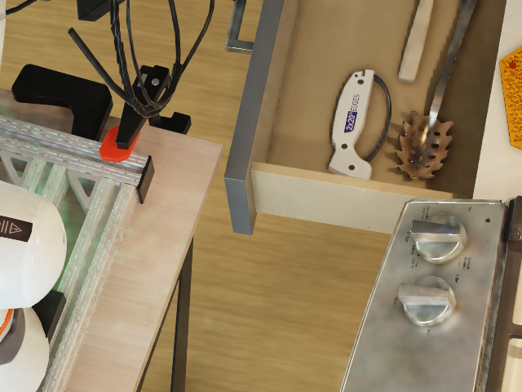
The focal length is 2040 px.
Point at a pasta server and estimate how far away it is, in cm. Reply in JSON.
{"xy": [437, 126], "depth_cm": 234.5}
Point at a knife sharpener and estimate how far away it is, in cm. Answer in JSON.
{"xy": [352, 91], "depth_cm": 236.8}
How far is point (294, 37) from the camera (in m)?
2.414
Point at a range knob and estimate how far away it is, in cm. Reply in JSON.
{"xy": [432, 296], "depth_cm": 203.0}
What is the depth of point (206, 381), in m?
3.002
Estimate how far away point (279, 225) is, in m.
3.091
